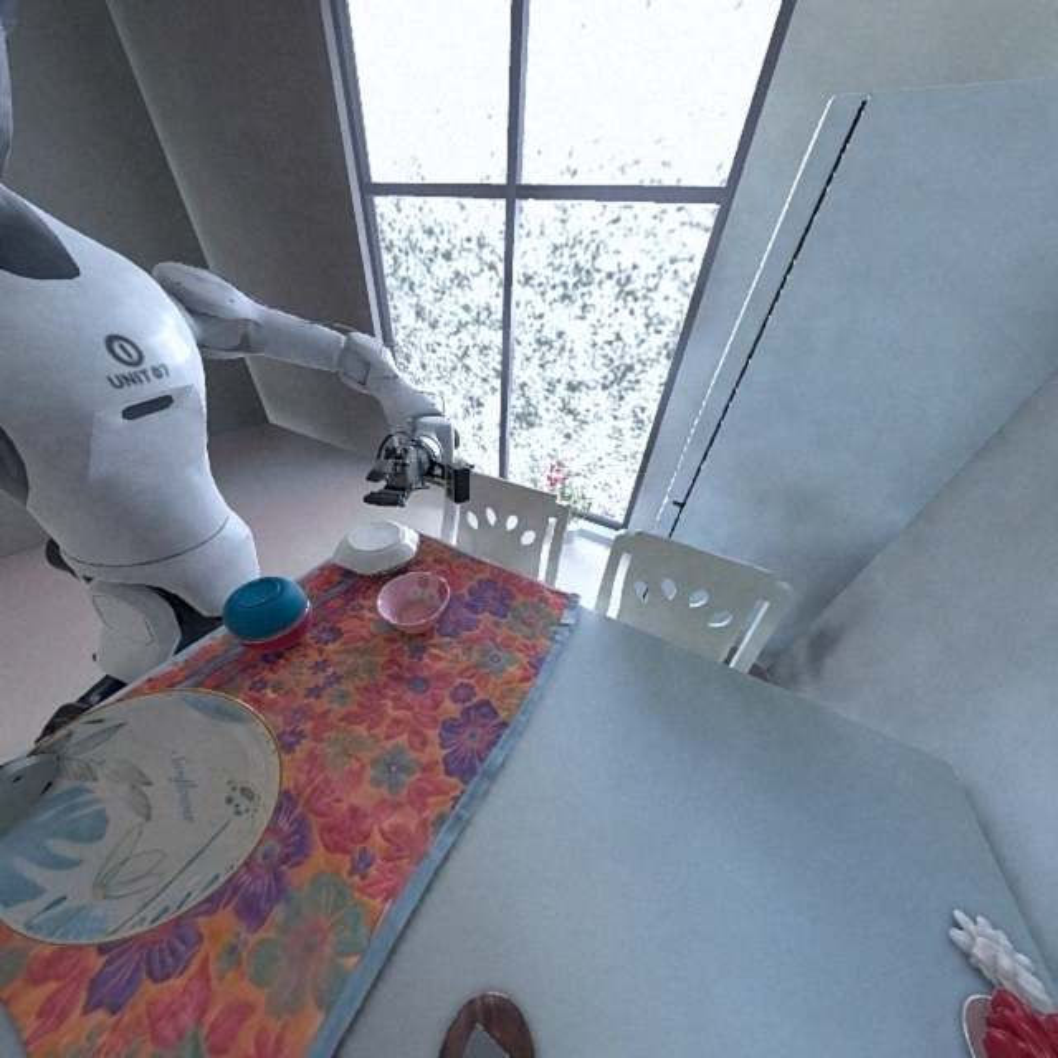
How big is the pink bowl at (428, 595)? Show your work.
Physical size ≈ 13.1 cm
Edge pixels: (386, 584), (440, 614)
Size in pixels = √((440 - 386)² + (614 - 584)²) = 62 px
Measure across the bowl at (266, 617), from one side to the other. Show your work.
Physical size ≈ 11.2 cm
Edge pixels: (250, 582), (278, 636)
Size in pixels = √((278 - 250)² + (636 - 582)²) = 61 px
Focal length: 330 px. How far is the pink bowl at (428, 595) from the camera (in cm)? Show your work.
Depth = focal length · physical size / size in pixels = 330 · 13.1 / 62 = 69.7 cm
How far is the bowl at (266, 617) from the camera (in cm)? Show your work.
Depth = focal length · physical size / size in pixels = 330 · 11.2 / 61 = 60.6 cm
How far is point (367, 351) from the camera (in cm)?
75.7
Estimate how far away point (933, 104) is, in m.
0.589
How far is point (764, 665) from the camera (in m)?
1.340
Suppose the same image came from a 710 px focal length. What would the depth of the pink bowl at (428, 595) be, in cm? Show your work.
Depth = focal length · physical size / size in pixels = 710 · 13.1 / 62 = 150.0 cm
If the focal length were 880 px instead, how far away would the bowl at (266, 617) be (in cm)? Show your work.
Depth = focal length · physical size / size in pixels = 880 · 11.2 / 61 = 161.6 cm
